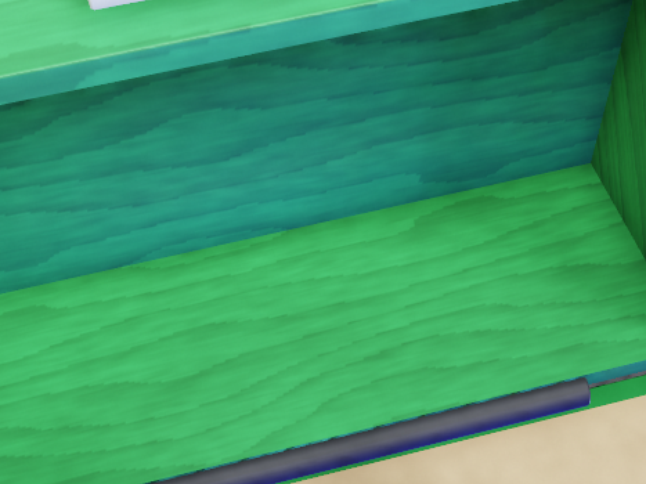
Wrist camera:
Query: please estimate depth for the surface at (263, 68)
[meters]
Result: About 0.164 m
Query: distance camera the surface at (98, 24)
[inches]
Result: About 4.4 in
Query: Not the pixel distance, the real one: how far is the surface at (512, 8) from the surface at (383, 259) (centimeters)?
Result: About 3.8 cm
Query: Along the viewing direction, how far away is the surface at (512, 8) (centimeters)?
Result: About 16.9 cm
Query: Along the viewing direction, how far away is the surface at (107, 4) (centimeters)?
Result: About 11.4 cm
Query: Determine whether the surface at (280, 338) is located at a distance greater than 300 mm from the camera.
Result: Nope
